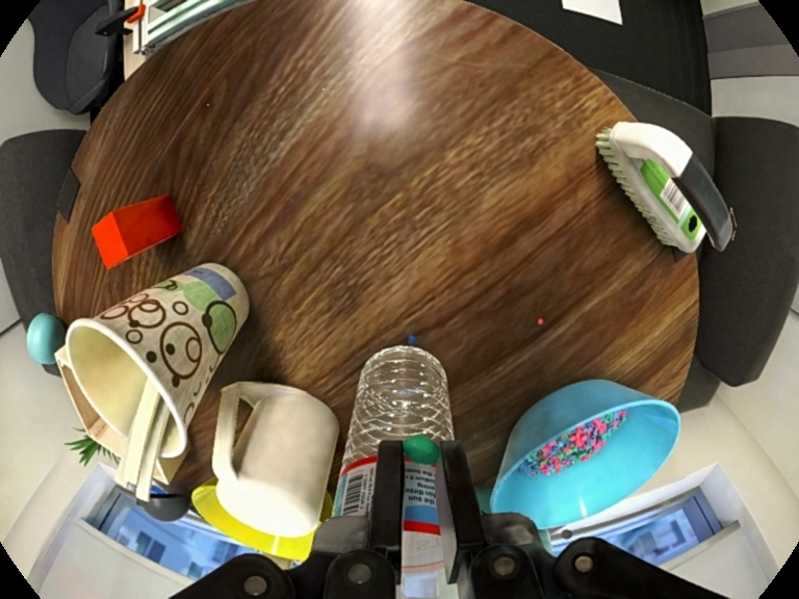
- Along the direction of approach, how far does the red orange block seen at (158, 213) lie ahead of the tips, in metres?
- Close to 0.106 m.
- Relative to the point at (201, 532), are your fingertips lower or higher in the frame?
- In the frame, the fingertips appear higher than the point at (201, 532).
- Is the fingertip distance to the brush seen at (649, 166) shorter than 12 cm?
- Nope
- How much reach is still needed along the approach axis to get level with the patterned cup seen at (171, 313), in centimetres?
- That'd be 5.7 cm.
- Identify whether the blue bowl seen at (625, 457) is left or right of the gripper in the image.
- Right, no doubt.
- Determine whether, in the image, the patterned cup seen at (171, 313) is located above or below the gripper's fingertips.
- In the image, the patterned cup seen at (171, 313) is above the gripper's fingertips.
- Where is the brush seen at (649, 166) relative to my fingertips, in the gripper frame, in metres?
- You'd move 0.140 m to the right, 0.109 m up and 0.081 m forward.
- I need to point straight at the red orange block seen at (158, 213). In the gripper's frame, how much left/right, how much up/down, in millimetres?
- In the tool frame, pointing the fingers straight at the red orange block seen at (158, 213) calls for a shift of 168 mm to the left and 81 mm up.
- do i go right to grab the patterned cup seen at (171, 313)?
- Nope
